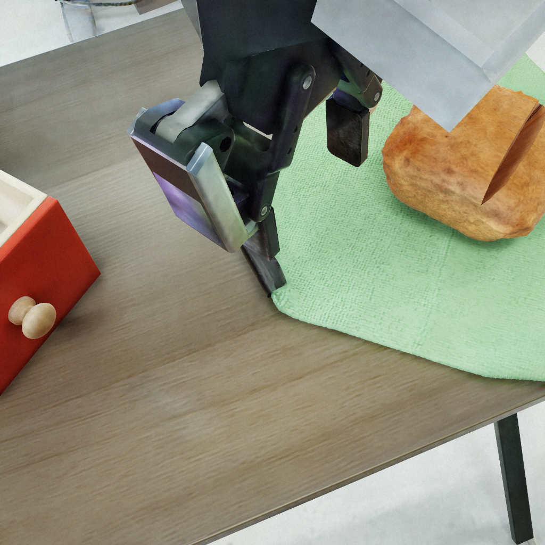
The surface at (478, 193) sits 356 mm from the camera.
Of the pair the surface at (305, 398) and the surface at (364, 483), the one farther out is the surface at (364, 483).
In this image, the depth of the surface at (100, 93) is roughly 512 mm.
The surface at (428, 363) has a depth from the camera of 362 mm.
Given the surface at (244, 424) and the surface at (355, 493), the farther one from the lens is the surface at (355, 493).
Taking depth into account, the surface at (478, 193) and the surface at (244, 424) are 196 mm apart.
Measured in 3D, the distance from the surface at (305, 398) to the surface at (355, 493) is 715 mm.
